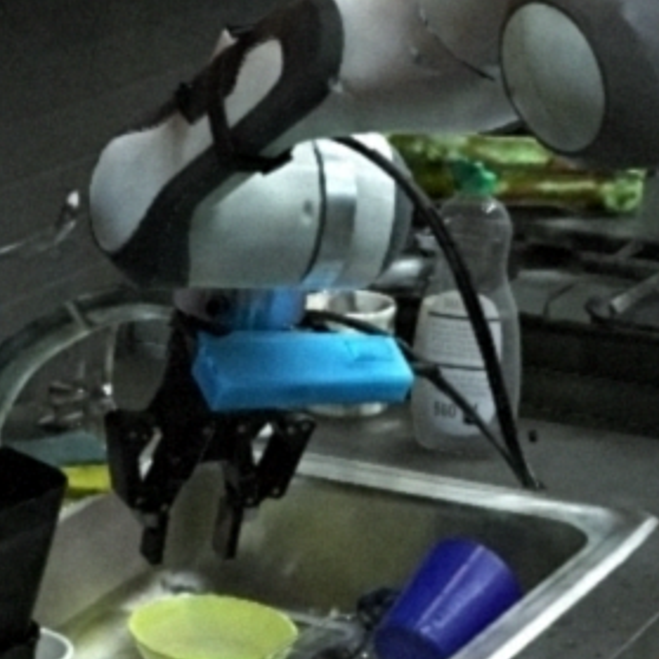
How much depth separates point column 643, row 10 from point column 211, row 565?
A: 0.65 metres
B: 0.41 metres
C: 1.04 metres
C

How much depth separates point column 220, row 142 from point column 655, row 461?
A: 0.77 metres
B: 0.45 metres
A

How much depth separates point column 608, row 627 from point column 161, row 322?
A: 2.49 metres
B: 0.58 metres
C: 1.20 metres
B

I need the actual distance from the tap spout @ column 95, row 305 to point column 608, row 627, not the on-screen one.
A: 0.41 metres
B: 0.76 metres
A

